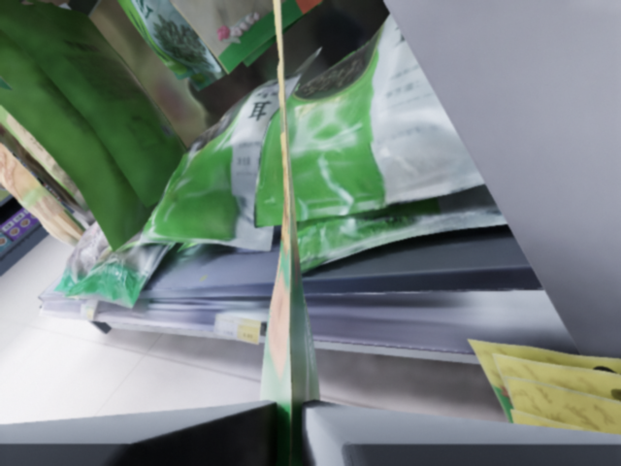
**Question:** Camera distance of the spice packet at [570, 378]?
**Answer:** 208 millimetres

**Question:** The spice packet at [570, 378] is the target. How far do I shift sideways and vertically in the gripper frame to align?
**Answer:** right by 121 millimetres, down by 31 millimetres

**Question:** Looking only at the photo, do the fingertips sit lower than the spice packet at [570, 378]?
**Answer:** yes

